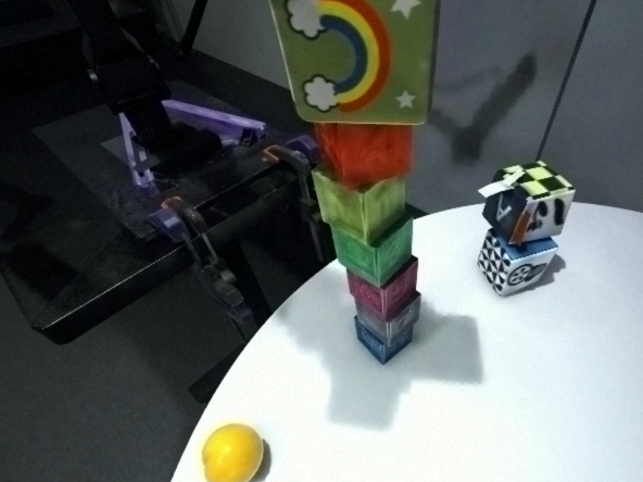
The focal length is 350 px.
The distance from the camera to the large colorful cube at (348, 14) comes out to 16.6 cm.
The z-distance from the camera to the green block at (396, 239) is 30.5 cm.
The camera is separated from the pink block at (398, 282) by 33.4 cm.
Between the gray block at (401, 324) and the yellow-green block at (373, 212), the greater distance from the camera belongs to the gray block.
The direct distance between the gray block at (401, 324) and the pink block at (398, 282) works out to 7.2 cm.
